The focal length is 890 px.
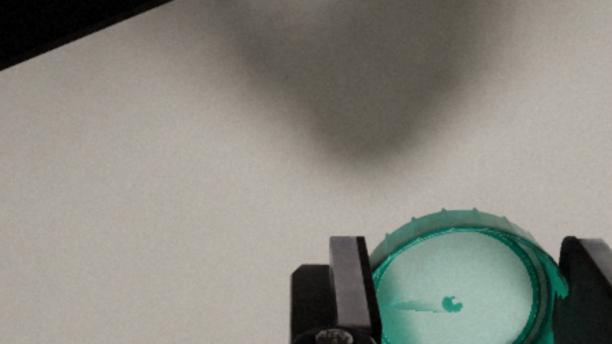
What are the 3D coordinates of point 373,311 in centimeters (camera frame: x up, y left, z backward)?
(-2.1, -1.0, -13.2)

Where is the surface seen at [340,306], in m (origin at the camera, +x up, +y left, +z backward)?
(-0.020, -0.005, -0.134)

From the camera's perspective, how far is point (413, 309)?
172mm

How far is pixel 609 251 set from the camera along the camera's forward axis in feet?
0.51

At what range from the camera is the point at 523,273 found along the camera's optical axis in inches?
6.68

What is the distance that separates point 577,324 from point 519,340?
2.3 centimetres

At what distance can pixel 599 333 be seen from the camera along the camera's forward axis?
14.2 cm

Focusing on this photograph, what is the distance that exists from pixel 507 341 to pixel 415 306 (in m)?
0.02

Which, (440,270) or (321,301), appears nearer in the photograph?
(321,301)

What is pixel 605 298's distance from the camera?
139 millimetres

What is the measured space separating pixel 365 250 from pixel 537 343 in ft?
0.14

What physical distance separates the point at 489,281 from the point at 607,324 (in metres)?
0.03

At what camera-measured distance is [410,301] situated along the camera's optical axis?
172 millimetres

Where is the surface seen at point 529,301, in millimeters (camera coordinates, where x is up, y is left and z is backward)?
(-25, -43, -172)

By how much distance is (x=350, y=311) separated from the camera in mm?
133

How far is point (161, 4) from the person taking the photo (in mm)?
209

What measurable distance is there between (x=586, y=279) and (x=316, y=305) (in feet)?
0.15

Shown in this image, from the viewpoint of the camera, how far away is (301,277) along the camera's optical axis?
15.4cm
